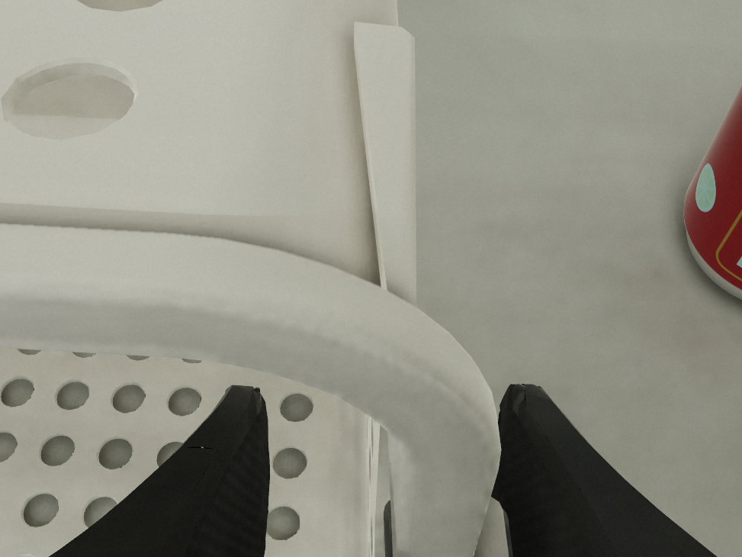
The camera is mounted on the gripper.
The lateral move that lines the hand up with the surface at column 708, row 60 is 117 mm to the right.
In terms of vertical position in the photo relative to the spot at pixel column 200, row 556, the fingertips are further up.
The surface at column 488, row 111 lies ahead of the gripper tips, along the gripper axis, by 194 mm.
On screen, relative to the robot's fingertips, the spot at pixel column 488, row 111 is higher.
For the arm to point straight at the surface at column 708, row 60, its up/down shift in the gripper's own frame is 14 mm up.
